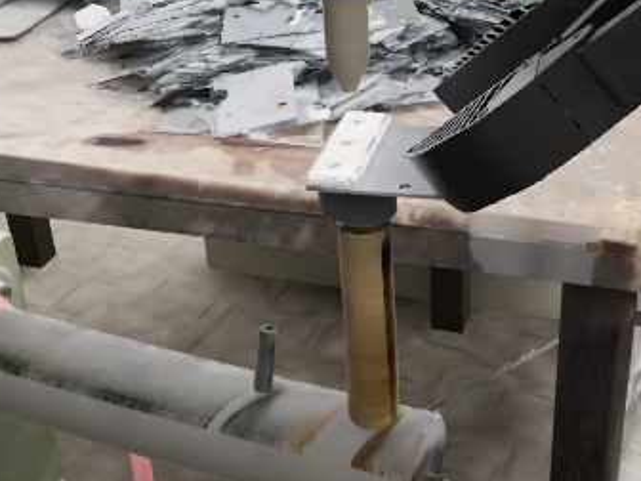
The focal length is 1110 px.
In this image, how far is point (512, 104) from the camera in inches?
12.93

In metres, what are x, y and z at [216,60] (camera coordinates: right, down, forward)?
(-0.088, -0.152, 0.934)

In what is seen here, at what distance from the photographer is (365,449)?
1.546 ft

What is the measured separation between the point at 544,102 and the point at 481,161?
2.9 centimetres

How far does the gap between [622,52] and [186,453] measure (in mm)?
286

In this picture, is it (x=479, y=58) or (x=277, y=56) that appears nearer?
(x=479, y=58)

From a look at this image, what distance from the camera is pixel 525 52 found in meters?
0.407

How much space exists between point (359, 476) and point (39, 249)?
1733 mm

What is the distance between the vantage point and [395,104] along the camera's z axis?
0.925 m

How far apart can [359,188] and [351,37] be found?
53 millimetres

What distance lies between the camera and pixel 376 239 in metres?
0.425

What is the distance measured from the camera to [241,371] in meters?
0.518

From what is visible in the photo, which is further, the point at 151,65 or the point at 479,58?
the point at 151,65

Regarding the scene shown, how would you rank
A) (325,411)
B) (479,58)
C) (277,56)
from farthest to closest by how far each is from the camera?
(277,56), (325,411), (479,58)

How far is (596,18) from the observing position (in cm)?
32.9

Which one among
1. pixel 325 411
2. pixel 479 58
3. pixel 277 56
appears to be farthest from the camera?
pixel 277 56

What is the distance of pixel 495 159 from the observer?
13.41 inches

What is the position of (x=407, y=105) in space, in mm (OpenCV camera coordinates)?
(73, -112, 923)

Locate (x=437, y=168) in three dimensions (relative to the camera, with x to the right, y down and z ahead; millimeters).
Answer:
(38, -23, 358)

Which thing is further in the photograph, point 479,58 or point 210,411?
point 210,411

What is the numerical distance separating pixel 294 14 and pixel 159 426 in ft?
1.723

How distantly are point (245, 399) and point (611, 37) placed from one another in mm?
255

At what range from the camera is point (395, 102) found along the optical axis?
929mm
